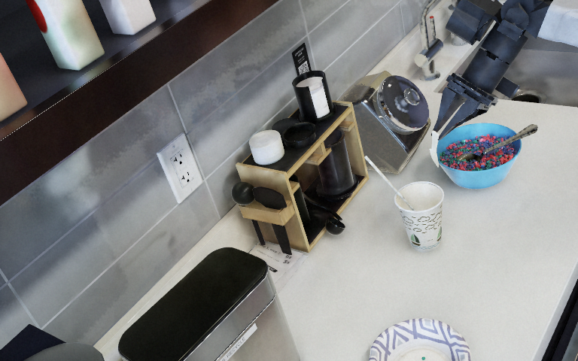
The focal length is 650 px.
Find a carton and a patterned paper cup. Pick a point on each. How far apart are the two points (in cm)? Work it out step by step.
Carton: pixel (69, 31), depth: about 59.8 cm
Patterned paper cup: pixel (424, 204), depth: about 122.5 cm
Difference across the image: about 49.2 cm
Depth difference = 122.5 - 59.8 = 62.7 cm
Distance = sqrt(difference across the image^2 + depth difference^2) = sqrt(49.2^2 + 62.7^2) = 79.7 cm
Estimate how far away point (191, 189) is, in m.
1.191
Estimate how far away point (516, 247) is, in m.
1.169
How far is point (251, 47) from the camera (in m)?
1.265
